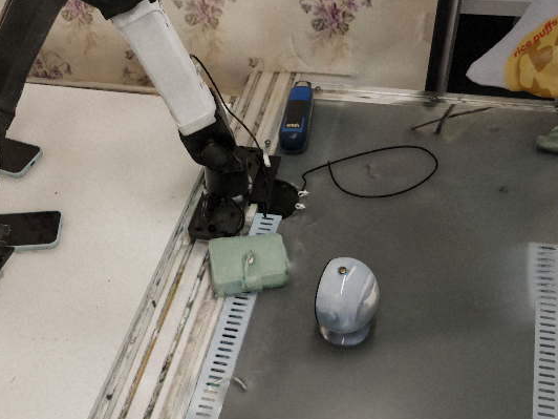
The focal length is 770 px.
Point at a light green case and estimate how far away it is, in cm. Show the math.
Pixel: (253, 259)
Edge pixels: (210, 267), (286, 258)
Span in the image = √((286 - 210)² + (267 - 258)²) = 77 px
True span ≈ 10.1 cm
Depth = focal length × true span / span in the image = 770 × 10.1 / 77 = 101.0 cm
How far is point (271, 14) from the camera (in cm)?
126.2
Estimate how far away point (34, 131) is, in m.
1.304
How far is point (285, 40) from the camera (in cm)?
129.1
